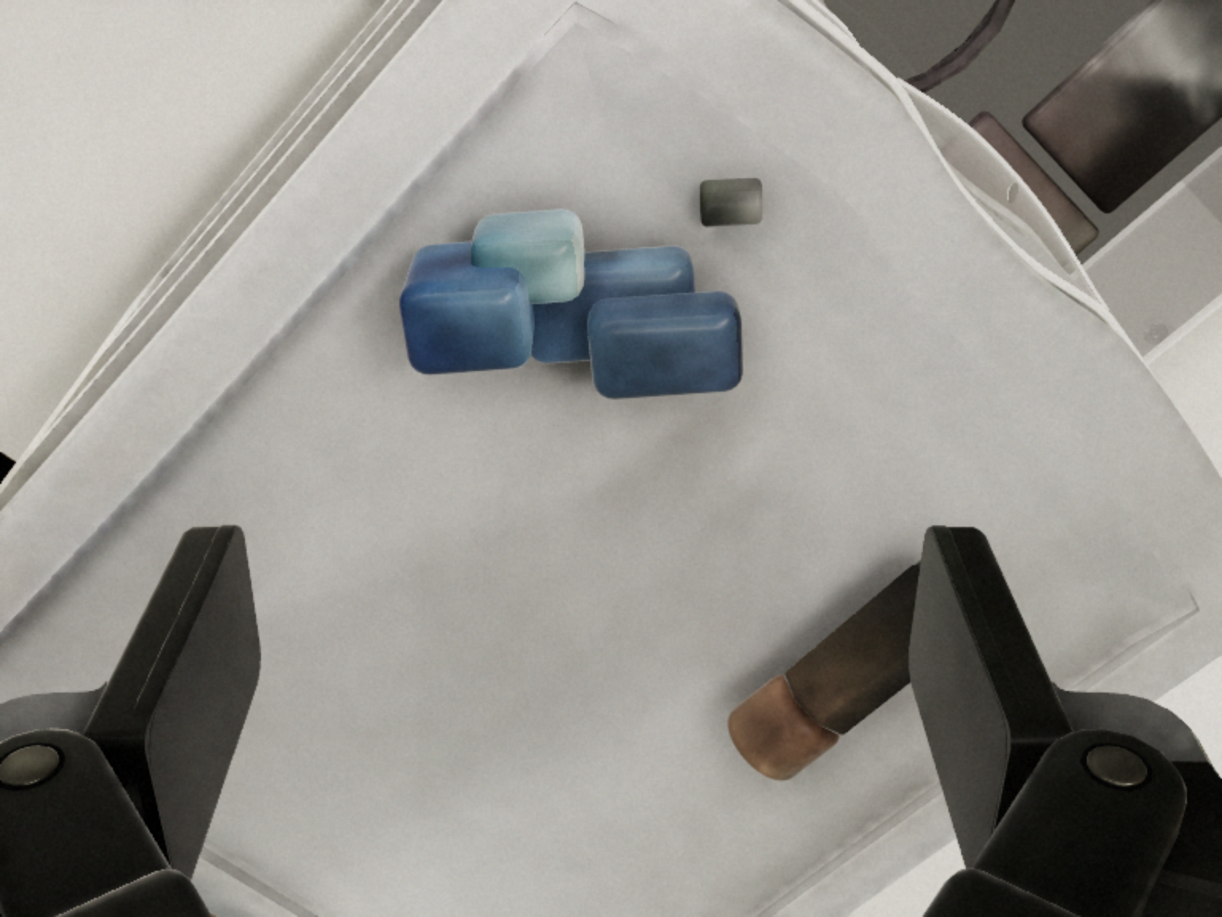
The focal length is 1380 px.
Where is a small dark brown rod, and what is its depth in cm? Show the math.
Pixel: (793, 721)
Endpoints: (819, 644), (873, 711)
Size in the image = sqrt((873 - 819)^2 + (711 - 644)^2) = 86 px
Physical size: about 1.5 cm
Distance = focal length * physical size / size in the image = 1380 * 1.5 / 86 = 24.1 cm
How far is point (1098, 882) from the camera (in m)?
0.105
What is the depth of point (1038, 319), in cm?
21.7
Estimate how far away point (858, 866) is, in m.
0.274
